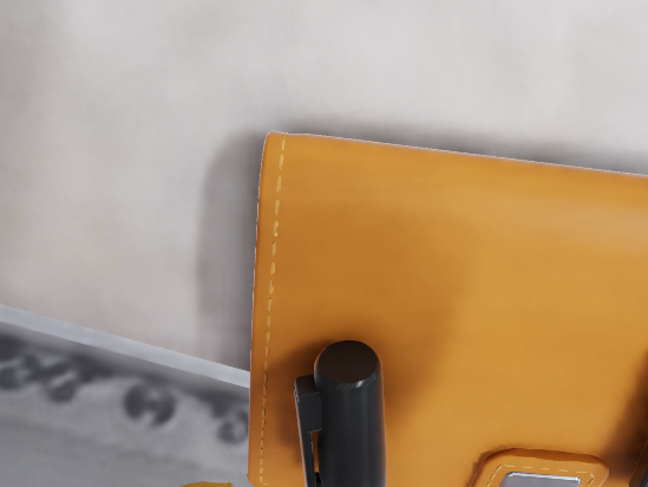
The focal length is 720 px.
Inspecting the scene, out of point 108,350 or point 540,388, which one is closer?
point 540,388

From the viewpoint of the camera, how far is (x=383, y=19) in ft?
0.304

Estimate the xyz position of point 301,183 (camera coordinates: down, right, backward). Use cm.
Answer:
(-0.8, -0.3, -9.3)

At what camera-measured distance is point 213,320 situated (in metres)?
0.127

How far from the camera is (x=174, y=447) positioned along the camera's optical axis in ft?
0.634

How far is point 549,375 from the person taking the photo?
0.109m

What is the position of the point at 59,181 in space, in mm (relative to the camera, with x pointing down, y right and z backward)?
(-9, -40, -111)

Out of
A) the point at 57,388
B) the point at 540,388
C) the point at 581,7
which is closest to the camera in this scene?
the point at 581,7

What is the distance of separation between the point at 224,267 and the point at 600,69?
0.212 feet

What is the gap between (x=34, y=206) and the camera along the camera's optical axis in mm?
114

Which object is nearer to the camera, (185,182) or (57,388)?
(185,182)

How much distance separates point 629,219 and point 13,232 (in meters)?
0.093

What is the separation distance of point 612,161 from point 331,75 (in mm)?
43

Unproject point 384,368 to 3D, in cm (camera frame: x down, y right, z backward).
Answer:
(1.9, 0.9, -11.0)

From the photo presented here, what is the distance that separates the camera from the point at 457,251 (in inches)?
3.81

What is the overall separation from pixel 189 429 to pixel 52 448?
3.5 cm

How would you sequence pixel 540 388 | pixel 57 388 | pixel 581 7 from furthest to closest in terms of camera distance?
1. pixel 57 388
2. pixel 540 388
3. pixel 581 7

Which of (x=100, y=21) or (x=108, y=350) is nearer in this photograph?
(x=100, y=21)

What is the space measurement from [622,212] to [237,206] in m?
0.056

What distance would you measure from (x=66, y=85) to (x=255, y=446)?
67 millimetres

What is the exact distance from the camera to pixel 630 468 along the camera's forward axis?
0.125m

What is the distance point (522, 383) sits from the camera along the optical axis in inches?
4.34

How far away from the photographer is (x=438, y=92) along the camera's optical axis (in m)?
0.098
